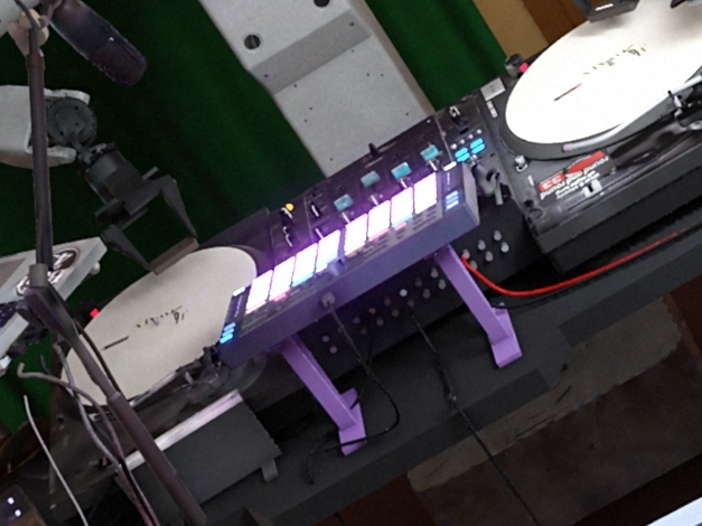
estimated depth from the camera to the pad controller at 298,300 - 2.7 metres.
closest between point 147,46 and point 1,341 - Point 1,341.
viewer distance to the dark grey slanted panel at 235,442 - 2.9 metres.
